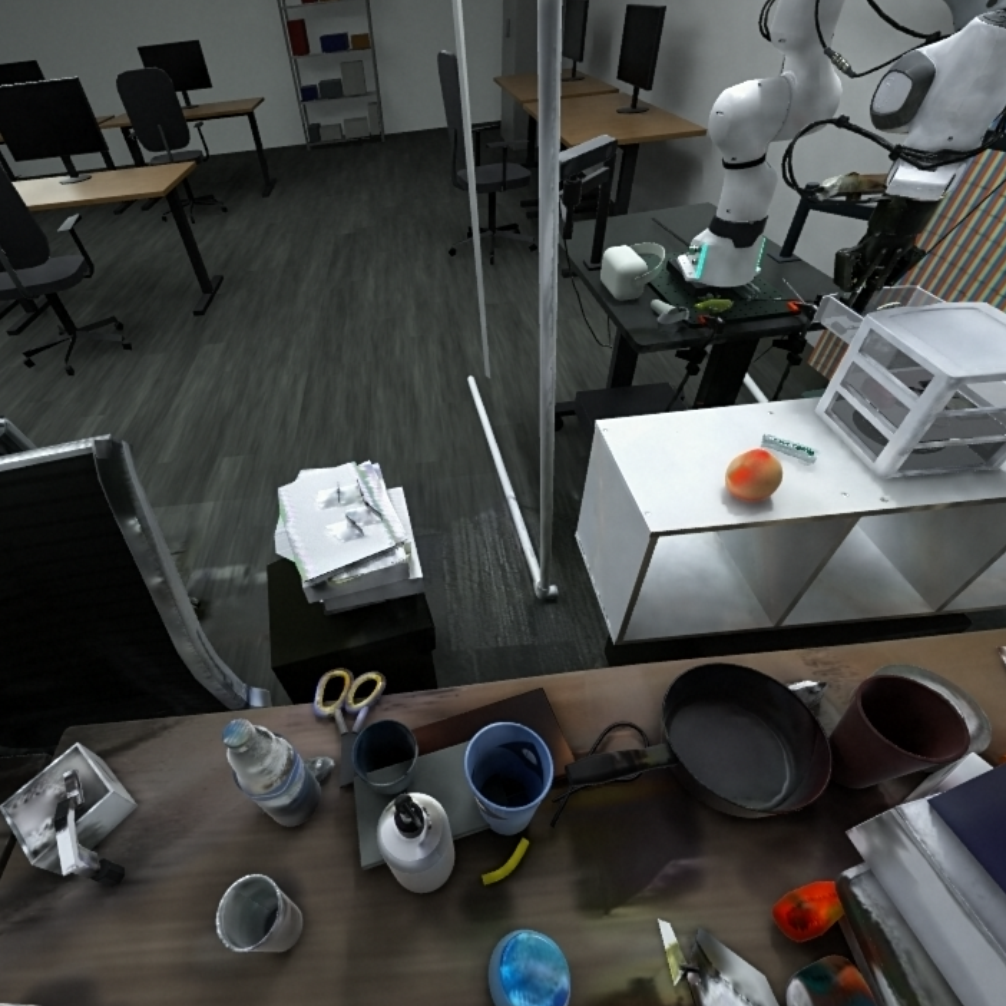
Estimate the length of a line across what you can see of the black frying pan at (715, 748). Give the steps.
True size ≈ 15.9 cm
Opposite edges: (693, 795), (718, 662)
Size in the image = √((718 − 693)² + (795 − 662)²) = 135 px
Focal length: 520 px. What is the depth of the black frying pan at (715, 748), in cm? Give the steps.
Depth = focal length × true size ÷ size in the image = 520 × 15.9 ÷ 135 = 61.2 cm
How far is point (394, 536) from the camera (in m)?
1.037
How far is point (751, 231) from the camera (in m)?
1.227
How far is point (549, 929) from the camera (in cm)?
52.8
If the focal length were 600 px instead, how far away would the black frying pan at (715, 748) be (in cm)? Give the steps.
Depth = focal length × true size ÷ size in the image = 600 × 15.9 ÷ 135 = 70.7 cm
